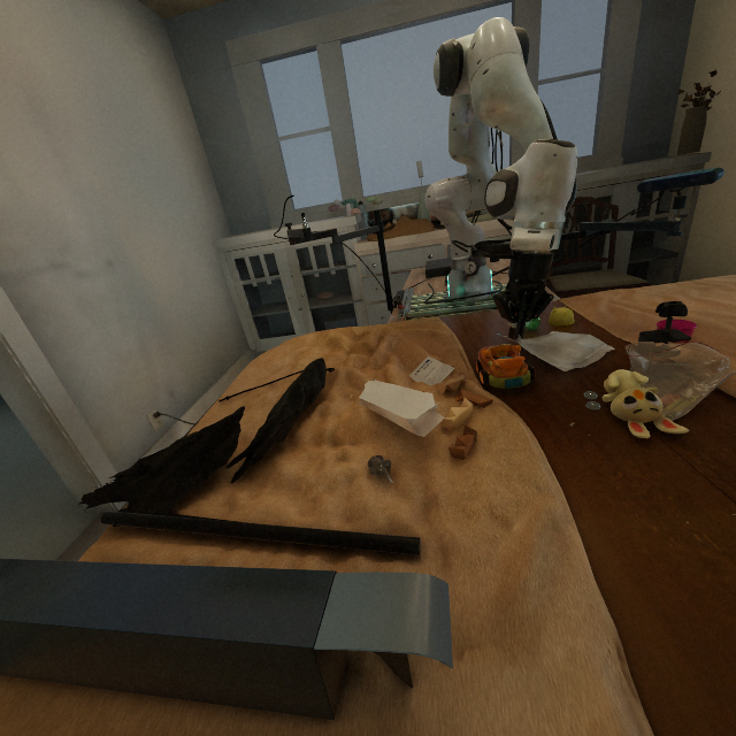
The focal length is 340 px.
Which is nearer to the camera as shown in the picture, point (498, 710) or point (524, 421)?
point (498, 710)

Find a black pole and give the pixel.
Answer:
[335,535]

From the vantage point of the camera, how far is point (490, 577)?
0.325m

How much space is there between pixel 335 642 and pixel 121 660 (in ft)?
0.635

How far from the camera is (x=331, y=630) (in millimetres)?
237

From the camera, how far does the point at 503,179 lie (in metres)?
0.643

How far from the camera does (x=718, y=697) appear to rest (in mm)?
238

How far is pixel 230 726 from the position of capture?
262mm

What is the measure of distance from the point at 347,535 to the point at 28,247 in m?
1.821

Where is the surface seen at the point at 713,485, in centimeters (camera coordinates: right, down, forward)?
(39.4, 13.4, 38.6)

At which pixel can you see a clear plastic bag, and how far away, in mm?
[675,369], 531 mm

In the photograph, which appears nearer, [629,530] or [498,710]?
[498,710]

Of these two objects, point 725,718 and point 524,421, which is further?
point 524,421

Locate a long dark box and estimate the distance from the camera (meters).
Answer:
[294,622], 0.247 meters

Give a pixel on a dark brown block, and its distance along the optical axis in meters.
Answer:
[459, 451], 0.475 meters

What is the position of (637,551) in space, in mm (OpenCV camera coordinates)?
(267, 182, 336)

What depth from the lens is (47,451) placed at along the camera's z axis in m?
1.479

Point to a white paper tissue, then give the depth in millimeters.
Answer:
[557,353], 708 millimeters

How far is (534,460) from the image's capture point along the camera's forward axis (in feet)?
1.481

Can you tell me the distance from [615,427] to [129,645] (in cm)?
61.3

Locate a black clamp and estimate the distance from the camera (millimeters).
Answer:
(667,309), 549 millimeters

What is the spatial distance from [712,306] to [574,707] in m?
0.959

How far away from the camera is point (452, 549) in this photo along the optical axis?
1.164ft
